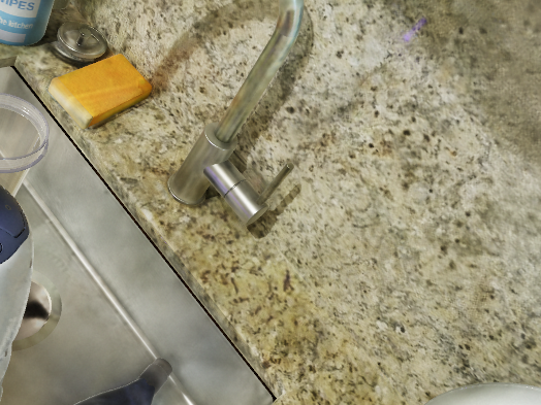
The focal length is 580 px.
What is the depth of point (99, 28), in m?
0.818
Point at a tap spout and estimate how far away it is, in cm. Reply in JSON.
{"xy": [293, 3], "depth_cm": 54.1}
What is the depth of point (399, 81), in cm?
58.5
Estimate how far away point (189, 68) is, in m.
0.742
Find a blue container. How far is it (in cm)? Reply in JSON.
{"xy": [18, 23], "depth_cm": 69.9}
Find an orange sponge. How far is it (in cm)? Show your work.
Pixel: (109, 97)
Opposite edges: (88, 65), (113, 115)
Size in the image = √((113 - 88)² + (115 - 65)²) = 56 px
Real size ≈ 7.1 cm
Distance from the camera = focal length × real size / size in the image = 580 × 7.1 / 56 = 73.5 cm
